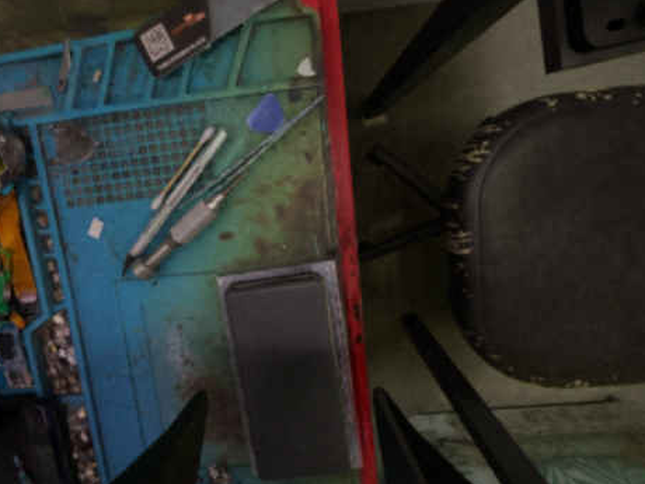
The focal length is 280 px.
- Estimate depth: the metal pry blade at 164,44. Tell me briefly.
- Depth: 0.184 meters.
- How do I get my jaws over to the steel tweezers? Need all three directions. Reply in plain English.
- Approximately 0.011 meters to the left, 0.155 meters up and 0.047 meters forward.
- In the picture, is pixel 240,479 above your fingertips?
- No.
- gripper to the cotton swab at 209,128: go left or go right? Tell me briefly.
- Confirmed: left.
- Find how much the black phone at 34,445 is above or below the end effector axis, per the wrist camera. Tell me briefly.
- I'd say 0.081 meters down.
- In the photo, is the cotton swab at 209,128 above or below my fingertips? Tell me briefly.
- The cotton swab at 209,128 appears above the fingertips in the photo.
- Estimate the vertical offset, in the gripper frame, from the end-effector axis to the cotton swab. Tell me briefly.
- Offset is 0.162 meters up.
